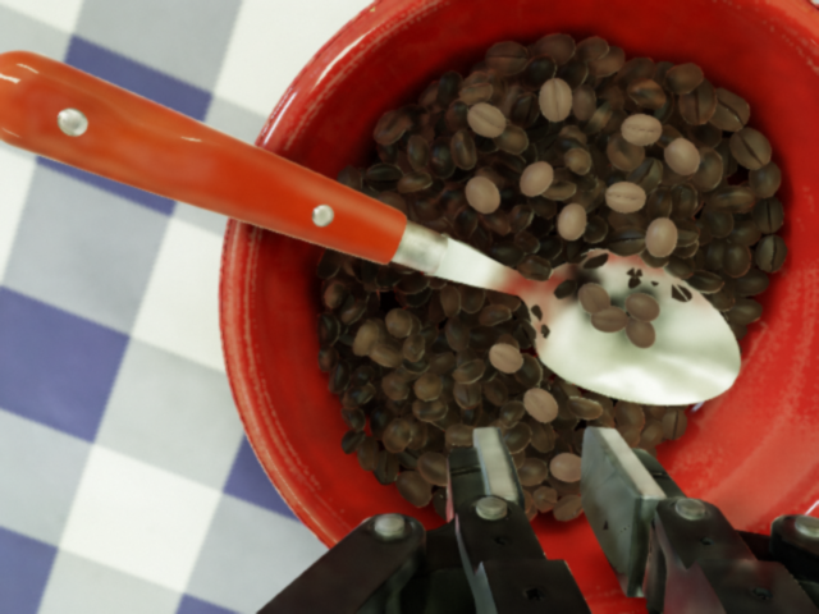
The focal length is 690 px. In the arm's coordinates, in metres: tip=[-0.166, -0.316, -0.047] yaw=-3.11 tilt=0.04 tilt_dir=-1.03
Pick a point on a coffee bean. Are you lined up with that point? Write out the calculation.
Coffee bean: at (552, 102)
Spot straight below the gripper: (529, 434)
Offset right in the picture ≈ 0.002 m
Offset up in the picture ≈ 0.085 m
Picture right, in the arm's axes = (cos(yaw), sin(yaw)) = (cos(-3.11), sin(-3.11)) = (-1.000, -0.032)
Picture up, in the arm's axes = (-sin(yaw), cos(yaw)) = (0.032, -1.000)
Move = offset right × picture right + offset up × picture up = 0.002 × (-1.000, -0.032) + 0.085 × (0.032, -1.000) = (0.001, -0.085) m
New position = tip + move = (-0.166, -0.316) + (0.001, -0.085) = (-0.165, -0.401) m
Length of the move = √(0.001² + (-0.085)²) = 0.085 m
Lined up (within 0.02 m)? 0.085 ≥ 0.02, so no
